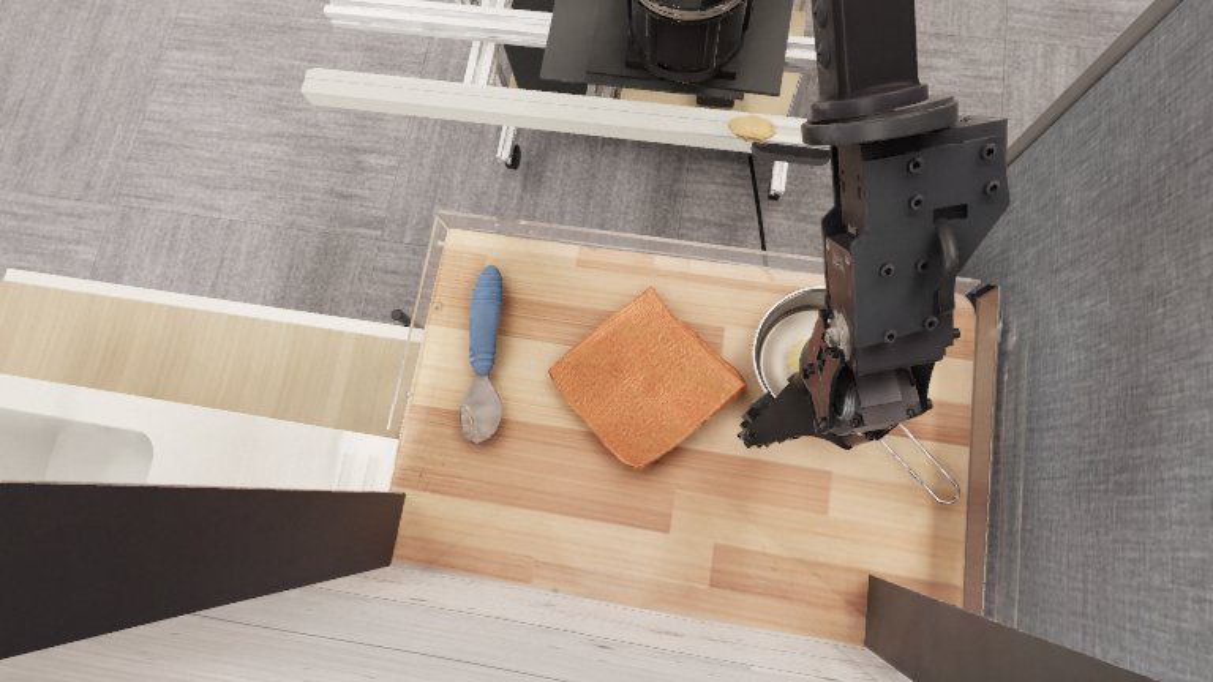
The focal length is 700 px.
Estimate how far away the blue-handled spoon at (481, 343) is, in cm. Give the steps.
Real size ≈ 12.4 cm
Endpoints: (480, 441), (482, 270)
Apparent size = √((482 − 480)² + (441 − 270)²) = 171 px
Depth = focal length × real size / apparent size = 700 × 12.4 / 171 = 50.8 cm
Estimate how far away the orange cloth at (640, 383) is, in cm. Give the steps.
Real size ≈ 9.8 cm
Endpoints: (589, 426), (698, 336)
Apparent size = √((698 − 589)² + (426 − 336)²) = 141 px
Depth = focal length × real size / apparent size = 700 × 9.8 / 141 = 48.7 cm
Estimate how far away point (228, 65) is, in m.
1.287
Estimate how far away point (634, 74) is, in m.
0.545
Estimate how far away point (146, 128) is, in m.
1.270
